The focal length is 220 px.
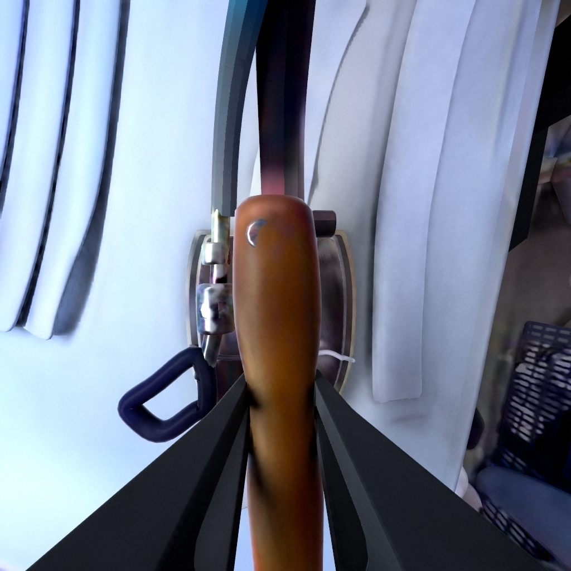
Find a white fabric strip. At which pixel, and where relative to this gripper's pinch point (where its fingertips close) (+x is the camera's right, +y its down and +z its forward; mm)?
[81,149], offset (-163, -154, 76)

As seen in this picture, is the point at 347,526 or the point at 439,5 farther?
the point at 439,5

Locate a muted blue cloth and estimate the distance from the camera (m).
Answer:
(552, 524), 0.773 m

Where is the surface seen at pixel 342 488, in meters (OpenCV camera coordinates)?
(0.019, 0.066, 0.072)

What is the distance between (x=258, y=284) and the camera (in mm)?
71

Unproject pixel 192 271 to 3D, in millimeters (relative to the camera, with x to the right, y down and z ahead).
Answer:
(-74, -11, 173)

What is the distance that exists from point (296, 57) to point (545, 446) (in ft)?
4.864

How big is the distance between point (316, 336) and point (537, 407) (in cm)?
142.1

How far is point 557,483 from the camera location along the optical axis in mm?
820

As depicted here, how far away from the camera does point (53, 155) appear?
176 millimetres

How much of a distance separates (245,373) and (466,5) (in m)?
0.342

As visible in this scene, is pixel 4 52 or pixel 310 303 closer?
pixel 310 303

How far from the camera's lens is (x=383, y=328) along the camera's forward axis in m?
0.199

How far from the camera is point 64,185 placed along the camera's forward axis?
0.180m

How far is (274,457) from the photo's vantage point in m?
0.080

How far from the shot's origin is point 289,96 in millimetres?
103

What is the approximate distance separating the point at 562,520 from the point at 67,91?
1.588 m

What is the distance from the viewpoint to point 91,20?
0.173 metres

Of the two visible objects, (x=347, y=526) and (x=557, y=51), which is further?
(x=557, y=51)
